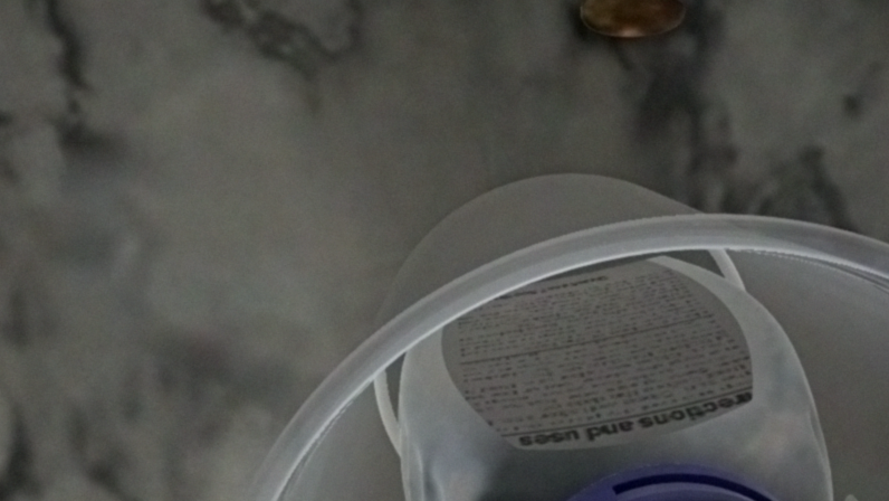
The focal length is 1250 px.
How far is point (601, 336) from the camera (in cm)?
21.5
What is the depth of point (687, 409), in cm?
17.3
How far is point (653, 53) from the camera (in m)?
0.26
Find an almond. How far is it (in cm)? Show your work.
Pixel: (602, 2)
Edge pixels: (580, 8), (684, 8)
Size in the image = 684 - 580 = 104 px
True size ~ 2.1 cm
Depth = focal length * true size / size in the image = 1250 * 2.1 / 104 = 25.2 cm
